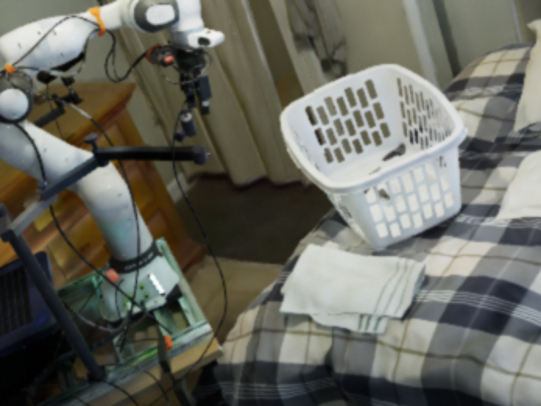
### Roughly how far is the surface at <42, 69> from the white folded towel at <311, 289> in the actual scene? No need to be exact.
0.8m

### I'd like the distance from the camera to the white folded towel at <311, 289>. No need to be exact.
2.3m

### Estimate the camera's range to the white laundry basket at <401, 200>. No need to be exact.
2.5m

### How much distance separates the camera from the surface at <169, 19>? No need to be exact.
2.2m

